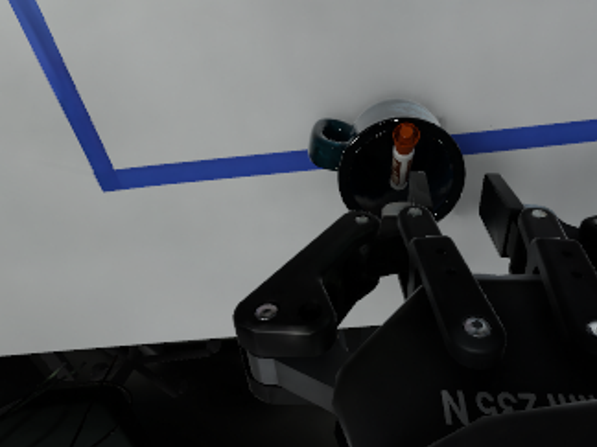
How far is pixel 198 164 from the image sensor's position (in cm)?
41.5

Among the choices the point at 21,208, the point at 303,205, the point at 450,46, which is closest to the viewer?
the point at 450,46

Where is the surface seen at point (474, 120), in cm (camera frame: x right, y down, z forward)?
(17.9, -10.4, 33.0)

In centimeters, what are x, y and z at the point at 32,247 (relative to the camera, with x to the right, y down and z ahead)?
(-30.4, 2.5, 51.6)

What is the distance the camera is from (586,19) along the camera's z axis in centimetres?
26.5

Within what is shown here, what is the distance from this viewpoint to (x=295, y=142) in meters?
0.380

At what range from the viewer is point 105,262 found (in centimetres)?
51.1

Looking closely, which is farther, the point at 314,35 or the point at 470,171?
the point at 470,171

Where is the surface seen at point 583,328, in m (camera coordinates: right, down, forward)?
(0.059, 0.022, 0.065)

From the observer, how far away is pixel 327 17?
12.32 inches

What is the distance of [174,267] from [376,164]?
289 millimetres

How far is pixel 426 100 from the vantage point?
0.330 m

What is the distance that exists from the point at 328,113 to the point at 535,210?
271mm

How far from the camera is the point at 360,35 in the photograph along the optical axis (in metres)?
0.314

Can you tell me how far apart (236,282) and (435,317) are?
0.429 metres

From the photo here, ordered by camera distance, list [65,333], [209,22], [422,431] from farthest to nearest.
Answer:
[65,333]
[209,22]
[422,431]

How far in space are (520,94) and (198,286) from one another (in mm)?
438

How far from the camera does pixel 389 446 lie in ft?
0.197

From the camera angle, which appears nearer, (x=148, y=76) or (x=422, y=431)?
(x=422, y=431)

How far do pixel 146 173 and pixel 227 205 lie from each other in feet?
0.291

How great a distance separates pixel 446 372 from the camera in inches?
2.73

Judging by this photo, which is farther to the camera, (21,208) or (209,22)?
(21,208)

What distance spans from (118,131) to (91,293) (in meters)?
0.240
